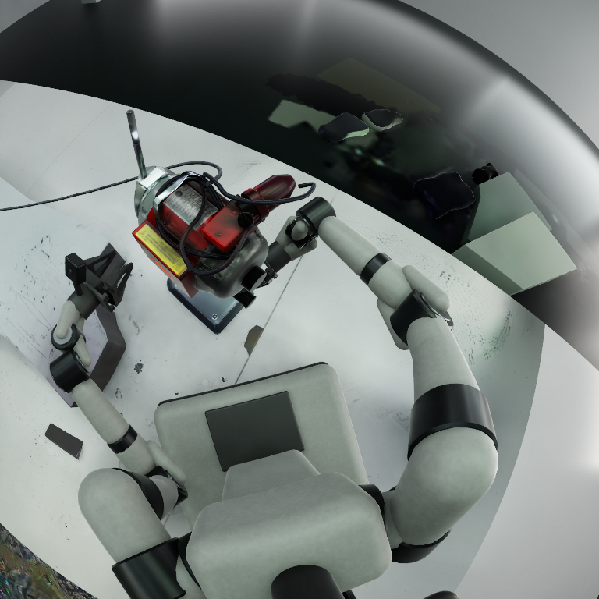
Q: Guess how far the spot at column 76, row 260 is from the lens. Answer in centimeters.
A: ~40.7 cm
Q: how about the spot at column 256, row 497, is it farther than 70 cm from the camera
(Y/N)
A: N
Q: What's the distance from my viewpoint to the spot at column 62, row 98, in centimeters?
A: ~103.8 cm
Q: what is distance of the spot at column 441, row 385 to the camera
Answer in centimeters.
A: ~27.1 cm
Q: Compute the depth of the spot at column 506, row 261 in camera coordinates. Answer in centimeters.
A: ~160.4 cm
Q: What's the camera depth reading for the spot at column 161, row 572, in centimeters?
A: ~19.2 cm
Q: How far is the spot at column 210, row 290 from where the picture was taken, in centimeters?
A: ~46.3 cm
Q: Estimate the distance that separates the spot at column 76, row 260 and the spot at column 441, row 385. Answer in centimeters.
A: ~55.0 cm
